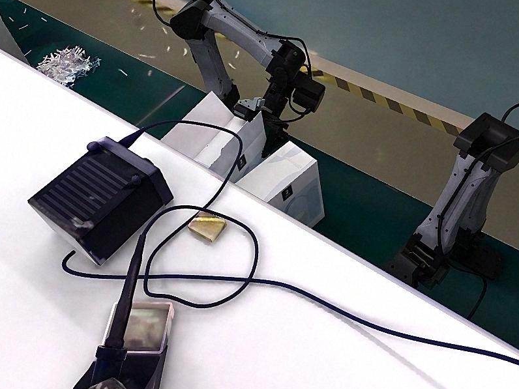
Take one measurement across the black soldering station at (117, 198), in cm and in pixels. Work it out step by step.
True size ~ 12.6 cm
Edges: (79, 158), (142, 225)
Size in pixels = sqrt((142 - 79)**2 + (225 - 158)**2) = 92 px
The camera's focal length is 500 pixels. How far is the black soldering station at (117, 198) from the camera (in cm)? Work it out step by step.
Distance from the camera = focal length * true size / size in pixels = 500 * 12.6 / 92 = 68.5 cm
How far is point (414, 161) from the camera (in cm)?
220.9
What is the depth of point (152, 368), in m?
0.548
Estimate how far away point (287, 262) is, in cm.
65.5
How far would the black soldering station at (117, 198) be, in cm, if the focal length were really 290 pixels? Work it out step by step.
Distance from the camera = focal length * true size / size in pixels = 290 * 12.6 / 92 = 39.7 cm
